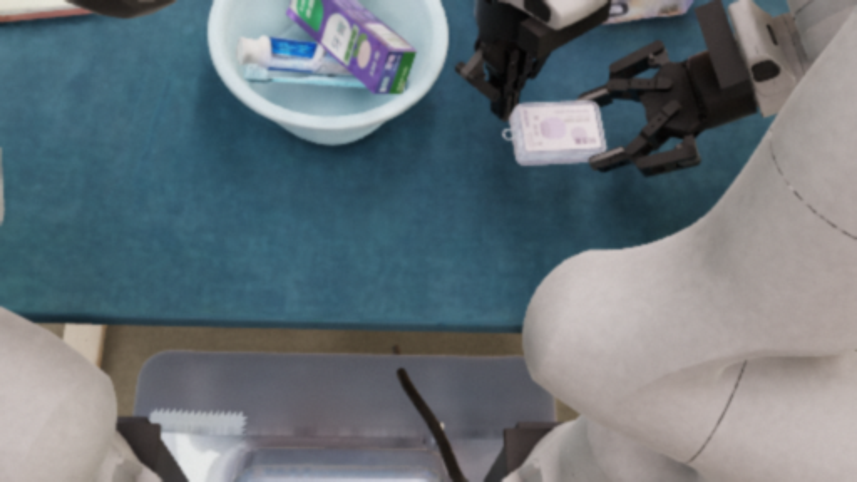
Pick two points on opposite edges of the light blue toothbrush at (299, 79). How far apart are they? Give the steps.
Real size ~ 12.6 cm
Endpoints: (244, 72), (355, 86)
Size in the image = sqrt((355 - 244)**2 + (86 - 72)**2) = 112 px
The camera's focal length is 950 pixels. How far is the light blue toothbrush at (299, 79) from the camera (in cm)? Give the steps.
Distance from the camera = focal length * real size / size in the image = 950 * 12.6 / 112 = 106.9 cm
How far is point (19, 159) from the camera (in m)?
1.023
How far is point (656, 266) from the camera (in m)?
0.550
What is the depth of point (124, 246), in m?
0.987
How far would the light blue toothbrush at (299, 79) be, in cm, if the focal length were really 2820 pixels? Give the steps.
Distance from the camera = focal length * real size / size in the image = 2820 * 12.6 / 112 = 317.2 cm
